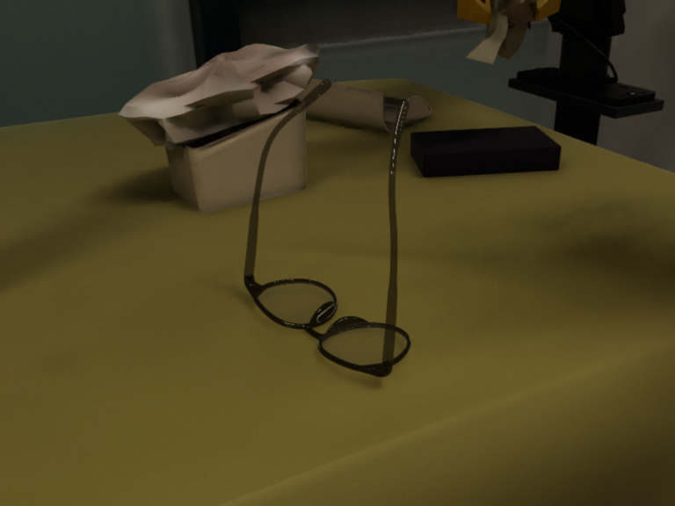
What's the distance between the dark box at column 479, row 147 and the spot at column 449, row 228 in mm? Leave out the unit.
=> 151
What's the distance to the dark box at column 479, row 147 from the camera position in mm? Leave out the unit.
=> 710
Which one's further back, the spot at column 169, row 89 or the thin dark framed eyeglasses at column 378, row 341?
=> spot at column 169, row 89
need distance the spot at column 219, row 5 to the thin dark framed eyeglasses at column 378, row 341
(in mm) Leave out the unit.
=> 960
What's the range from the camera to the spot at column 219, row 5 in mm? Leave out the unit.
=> 1228
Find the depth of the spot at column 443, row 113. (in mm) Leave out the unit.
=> 933
